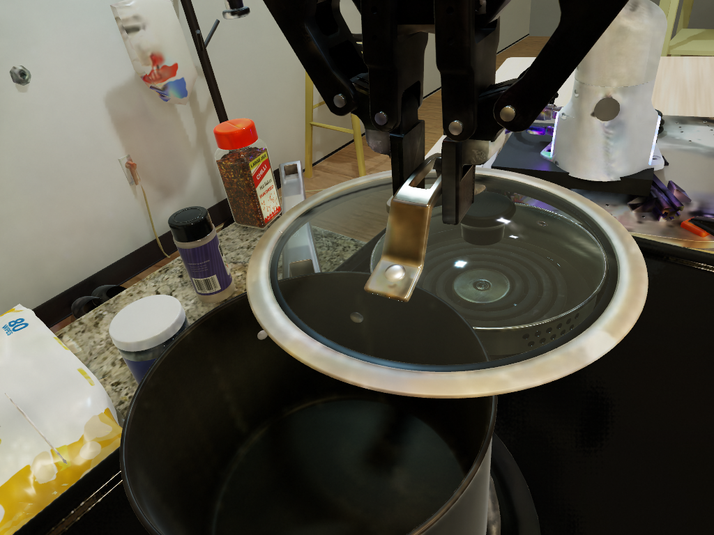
Point (x=399, y=168) sits 20.4 centimetres from the camera.
The z-distance from the camera to the small spice jar at (x=201, y=256) is 55.4 centimetres.
Point (x=71, y=368) is farther from the camera than the glass lid at (x=400, y=285) by 26.1 centimetres.
Looking through the camera, point (x=495, y=439) is about 33.5 centimetres away.
Looking through the camera, point (x=581, y=6) is about 14.1 centimetres away.
Point (x=338, y=403) sits 36.1 centimetres from the camera.
Of point (x=149, y=464) and point (x=451, y=439), the one with the larger depth is point (x=451, y=439).
